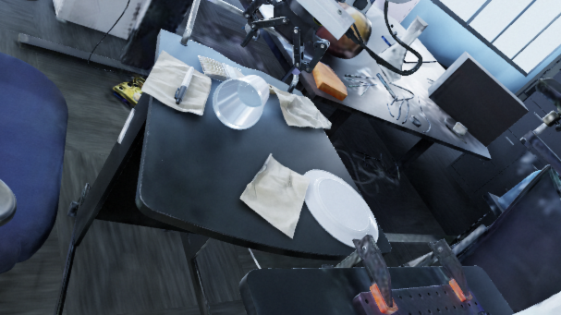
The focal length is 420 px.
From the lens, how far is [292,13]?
2.314 feet

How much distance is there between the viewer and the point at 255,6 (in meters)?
0.716

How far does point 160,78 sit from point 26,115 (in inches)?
11.81

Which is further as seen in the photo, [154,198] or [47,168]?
[47,168]

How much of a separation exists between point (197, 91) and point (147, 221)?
48.0 cm

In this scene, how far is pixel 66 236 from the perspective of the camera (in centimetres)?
123.8

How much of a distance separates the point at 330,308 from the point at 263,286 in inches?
3.67

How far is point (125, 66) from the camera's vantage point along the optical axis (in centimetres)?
193.9

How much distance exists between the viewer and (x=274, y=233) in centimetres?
64.4

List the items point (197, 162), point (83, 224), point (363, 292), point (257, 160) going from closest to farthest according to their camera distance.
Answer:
1. point (363, 292)
2. point (197, 162)
3. point (257, 160)
4. point (83, 224)

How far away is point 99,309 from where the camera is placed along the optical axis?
1.142 metres

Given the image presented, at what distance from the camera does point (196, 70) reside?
845 mm

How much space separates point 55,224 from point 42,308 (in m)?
0.265

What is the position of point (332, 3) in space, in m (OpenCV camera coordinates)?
(0.075, -0.223, 0.618)

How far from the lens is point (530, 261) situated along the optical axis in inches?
52.06

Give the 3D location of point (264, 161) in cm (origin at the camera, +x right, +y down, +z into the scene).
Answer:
(-2.8, 0.8, 76.8)

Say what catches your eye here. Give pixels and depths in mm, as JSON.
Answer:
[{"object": "beige napkin", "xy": [272, 194], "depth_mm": 703}, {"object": "clear plastic cup", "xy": [247, 94], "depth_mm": 860}, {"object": "white plate", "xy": [340, 222], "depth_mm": 750}]

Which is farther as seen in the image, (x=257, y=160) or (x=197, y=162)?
(x=257, y=160)
